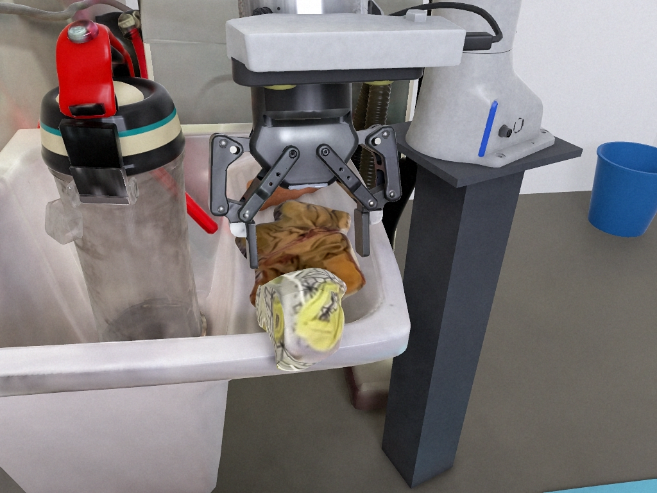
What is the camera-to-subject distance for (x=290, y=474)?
47.47 inches

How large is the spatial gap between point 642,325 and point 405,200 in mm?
967

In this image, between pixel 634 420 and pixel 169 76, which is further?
pixel 634 420

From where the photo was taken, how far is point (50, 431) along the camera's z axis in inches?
19.84

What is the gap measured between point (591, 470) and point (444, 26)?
1213 mm

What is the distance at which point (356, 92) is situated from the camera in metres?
1.238

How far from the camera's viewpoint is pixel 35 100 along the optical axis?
89.2 centimetres

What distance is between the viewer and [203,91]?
1183mm

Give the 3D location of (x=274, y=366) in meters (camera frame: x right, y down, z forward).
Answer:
(-0.043, 0.096, 0.447)

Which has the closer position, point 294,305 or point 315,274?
point 294,305

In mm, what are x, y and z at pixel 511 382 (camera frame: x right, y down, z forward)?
(476, 355, 1449)

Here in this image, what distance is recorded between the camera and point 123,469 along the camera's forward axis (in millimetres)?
565

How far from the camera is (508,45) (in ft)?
2.315

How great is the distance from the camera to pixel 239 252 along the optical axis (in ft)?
2.120

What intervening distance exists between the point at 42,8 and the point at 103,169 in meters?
0.550

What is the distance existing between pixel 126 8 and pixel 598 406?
58.02 inches
